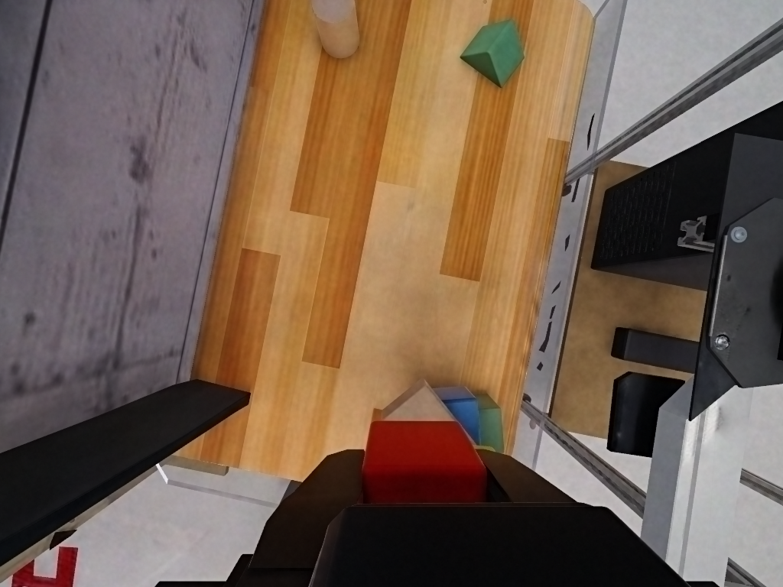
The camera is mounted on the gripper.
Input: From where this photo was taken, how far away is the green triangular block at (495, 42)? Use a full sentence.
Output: From the viewpoint of this photo, the green triangular block at (495, 42) is 20.5 cm away.
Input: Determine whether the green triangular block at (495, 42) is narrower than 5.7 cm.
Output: Yes.
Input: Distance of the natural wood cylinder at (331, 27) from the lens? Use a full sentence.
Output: In camera coordinates, the natural wood cylinder at (331, 27) has a depth of 19.9 cm.
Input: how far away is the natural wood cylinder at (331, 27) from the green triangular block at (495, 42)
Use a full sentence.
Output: A string stretched from the green triangular block at (495, 42) to the natural wood cylinder at (331, 27) would measure 11.1 cm.
